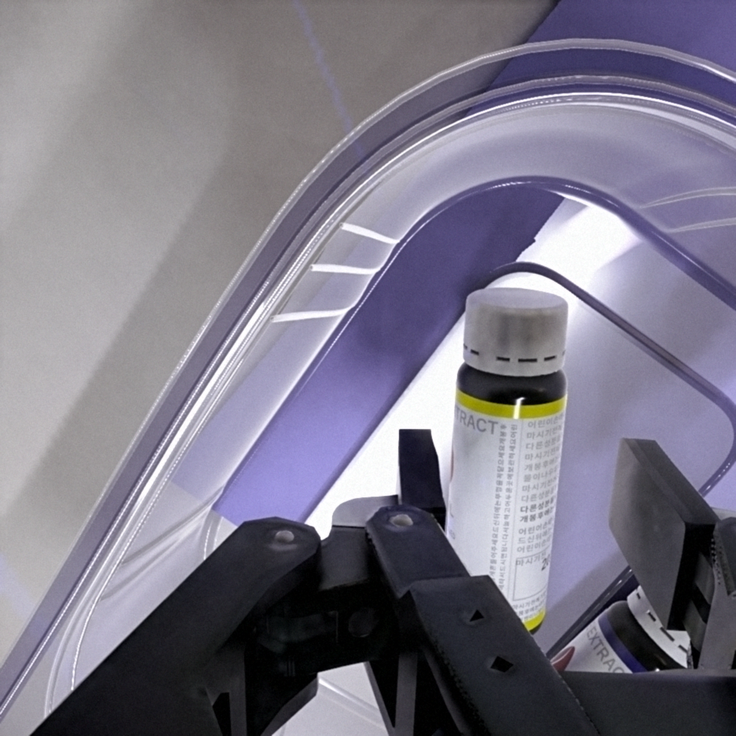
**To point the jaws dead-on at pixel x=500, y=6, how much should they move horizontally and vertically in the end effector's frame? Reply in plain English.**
It's 0.6 cm to the left and 9.5 cm up.

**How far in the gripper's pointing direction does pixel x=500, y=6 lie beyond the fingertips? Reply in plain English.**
Pixel x=500, y=6: 2.1 cm.

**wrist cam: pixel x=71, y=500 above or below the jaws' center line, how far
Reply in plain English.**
It's 1.9 cm down.

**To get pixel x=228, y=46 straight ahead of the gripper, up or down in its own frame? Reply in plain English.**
You'd move up.

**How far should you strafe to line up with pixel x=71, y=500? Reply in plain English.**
Close to 10.7 cm to the left.

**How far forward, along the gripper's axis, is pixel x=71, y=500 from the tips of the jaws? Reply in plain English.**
About 2.1 cm, forward only.

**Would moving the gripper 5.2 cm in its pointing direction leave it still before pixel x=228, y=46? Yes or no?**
No

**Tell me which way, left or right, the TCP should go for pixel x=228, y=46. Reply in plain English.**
Confirmed: left.

